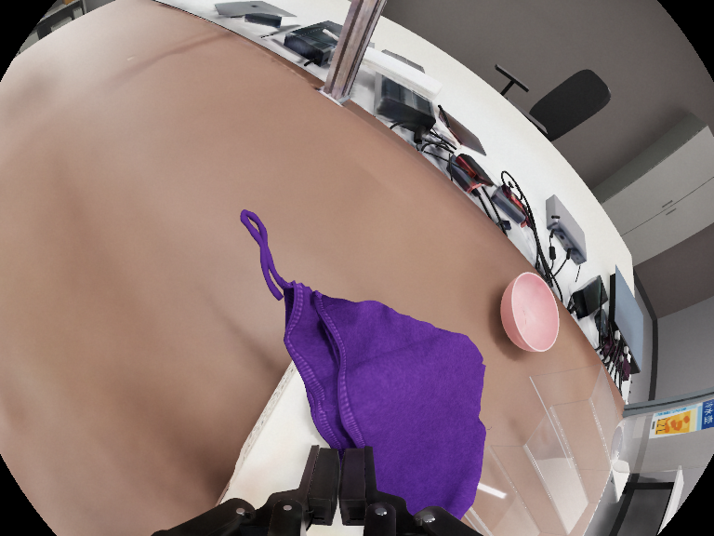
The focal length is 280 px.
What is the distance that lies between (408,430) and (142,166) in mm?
486

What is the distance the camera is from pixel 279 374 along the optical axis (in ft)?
0.963

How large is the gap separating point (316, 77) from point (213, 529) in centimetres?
69.8

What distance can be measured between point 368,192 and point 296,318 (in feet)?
1.053

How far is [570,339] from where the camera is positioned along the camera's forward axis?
469 mm

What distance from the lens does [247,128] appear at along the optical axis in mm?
408

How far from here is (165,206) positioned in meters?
0.318

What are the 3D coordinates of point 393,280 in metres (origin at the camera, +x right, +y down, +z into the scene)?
(0.051, 0.018, 0.384)

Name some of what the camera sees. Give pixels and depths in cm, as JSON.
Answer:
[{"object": "pink bowl", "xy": [537, 314], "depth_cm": 42.8}, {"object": "gray electronic box", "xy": [566, 233], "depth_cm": 56.3}, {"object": "purple towel", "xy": [357, 353], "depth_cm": 16.3}, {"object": "translucent bottle", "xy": [624, 430], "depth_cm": 21.1}, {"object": "big adapter", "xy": [588, 297], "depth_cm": 50.8}]

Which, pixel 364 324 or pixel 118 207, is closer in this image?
pixel 364 324

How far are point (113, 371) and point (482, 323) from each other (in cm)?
52.3

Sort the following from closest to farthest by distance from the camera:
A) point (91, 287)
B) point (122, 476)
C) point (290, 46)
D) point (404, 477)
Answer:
point (404, 477) → point (122, 476) → point (91, 287) → point (290, 46)

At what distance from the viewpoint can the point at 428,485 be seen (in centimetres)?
13.7

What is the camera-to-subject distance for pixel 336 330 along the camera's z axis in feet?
0.530

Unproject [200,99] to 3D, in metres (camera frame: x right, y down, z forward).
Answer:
(-0.302, -0.325, 0.405)

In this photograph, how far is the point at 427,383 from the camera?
0.495 ft

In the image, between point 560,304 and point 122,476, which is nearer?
point 122,476

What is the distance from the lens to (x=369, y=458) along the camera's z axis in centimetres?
12.3
